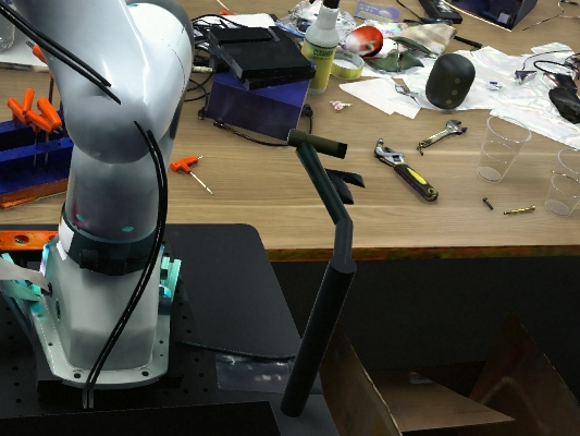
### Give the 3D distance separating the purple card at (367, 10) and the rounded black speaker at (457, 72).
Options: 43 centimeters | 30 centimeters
43 centimeters

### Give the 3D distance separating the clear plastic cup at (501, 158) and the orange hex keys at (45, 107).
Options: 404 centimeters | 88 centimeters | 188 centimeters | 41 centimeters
88 centimeters

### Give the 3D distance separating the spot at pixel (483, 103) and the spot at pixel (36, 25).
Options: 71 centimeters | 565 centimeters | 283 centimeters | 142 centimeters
142 centimeters

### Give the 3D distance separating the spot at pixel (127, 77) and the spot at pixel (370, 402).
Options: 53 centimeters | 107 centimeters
107 centimeters

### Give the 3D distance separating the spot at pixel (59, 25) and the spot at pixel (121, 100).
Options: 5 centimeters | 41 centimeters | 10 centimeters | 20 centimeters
10 centimeters

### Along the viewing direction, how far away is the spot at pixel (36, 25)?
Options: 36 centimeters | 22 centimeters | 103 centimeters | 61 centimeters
103 centimeters

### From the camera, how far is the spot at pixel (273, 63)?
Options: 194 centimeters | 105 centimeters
194 centimeters

